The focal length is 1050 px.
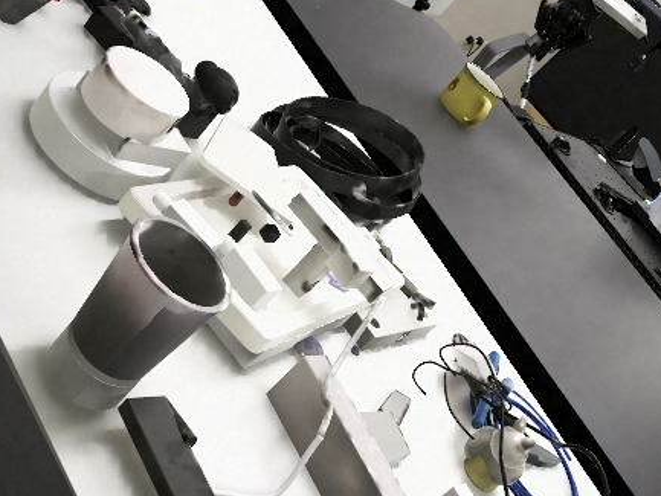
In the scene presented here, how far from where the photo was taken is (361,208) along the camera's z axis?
136.3cm

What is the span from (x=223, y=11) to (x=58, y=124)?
672 millimetres

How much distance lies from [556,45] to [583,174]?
442 millimetres

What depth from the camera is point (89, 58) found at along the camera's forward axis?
1.240 meters

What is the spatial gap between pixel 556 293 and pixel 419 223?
25.8 cm

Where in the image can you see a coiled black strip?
(406, 167)

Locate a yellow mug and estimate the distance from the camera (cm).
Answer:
(475,89), 193.3 cm

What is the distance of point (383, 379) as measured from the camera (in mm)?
1182

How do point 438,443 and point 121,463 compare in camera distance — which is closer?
point 121,463

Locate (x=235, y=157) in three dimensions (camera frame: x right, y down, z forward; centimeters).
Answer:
(-10.3, -9.8, 114.7)

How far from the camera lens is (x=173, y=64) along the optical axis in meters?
1.189

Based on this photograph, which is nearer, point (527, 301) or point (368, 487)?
point (368, 487)

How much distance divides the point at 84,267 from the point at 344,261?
0.252 metres

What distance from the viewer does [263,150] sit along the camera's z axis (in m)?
1.229

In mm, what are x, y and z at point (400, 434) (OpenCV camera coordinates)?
(73, 194, 1095)

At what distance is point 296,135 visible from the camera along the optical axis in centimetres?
147.0

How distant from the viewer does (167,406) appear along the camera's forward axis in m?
0.847

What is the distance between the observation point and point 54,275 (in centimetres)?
92.2

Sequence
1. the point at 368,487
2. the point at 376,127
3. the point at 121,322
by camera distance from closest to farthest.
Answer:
the point at 121,322 → the point at 368,487 → the point at 376,127
